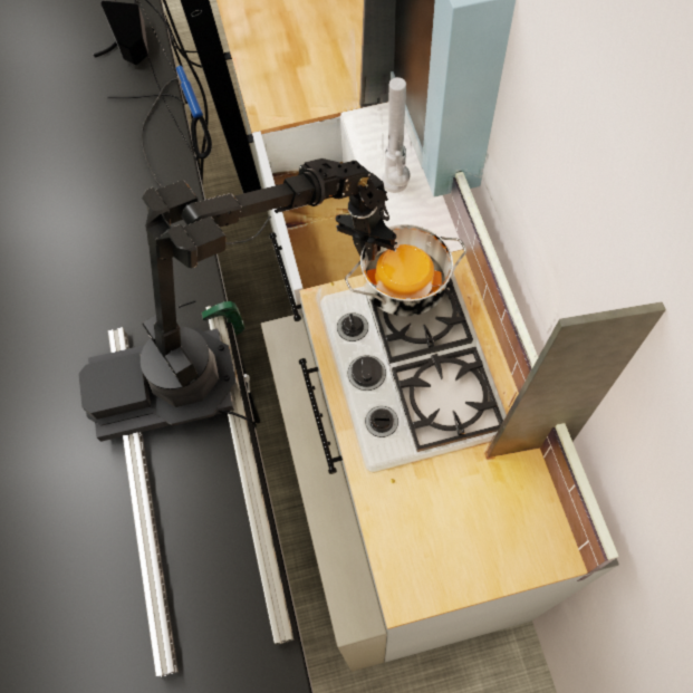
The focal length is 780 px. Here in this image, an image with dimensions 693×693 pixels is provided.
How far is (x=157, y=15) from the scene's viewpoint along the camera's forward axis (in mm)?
1625

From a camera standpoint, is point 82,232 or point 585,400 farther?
point 82,232

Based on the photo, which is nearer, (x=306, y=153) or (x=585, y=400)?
(x=585, y=400)

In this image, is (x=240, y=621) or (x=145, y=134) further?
(x=145, y=134)

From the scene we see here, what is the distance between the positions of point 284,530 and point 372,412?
0.773 meters

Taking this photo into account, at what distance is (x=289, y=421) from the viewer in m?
1.291

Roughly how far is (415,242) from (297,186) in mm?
301

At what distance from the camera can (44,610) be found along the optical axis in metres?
1.111

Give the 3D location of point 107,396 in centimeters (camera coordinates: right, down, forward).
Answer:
(-36.1, 7.6, 117.2)

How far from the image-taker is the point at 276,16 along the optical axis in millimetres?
1584

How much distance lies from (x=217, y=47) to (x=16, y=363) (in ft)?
2.743

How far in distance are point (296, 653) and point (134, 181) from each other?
879mm

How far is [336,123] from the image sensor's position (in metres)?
1.490

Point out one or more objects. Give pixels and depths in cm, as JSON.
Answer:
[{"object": "silver metal pot", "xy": [405, 231], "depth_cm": 122.3}]

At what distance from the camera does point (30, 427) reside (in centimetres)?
123.4

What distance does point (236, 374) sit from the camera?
4.071ft

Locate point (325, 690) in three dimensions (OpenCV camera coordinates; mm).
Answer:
(-46, 754, 1697)

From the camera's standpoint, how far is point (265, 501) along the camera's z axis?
46.00 inches
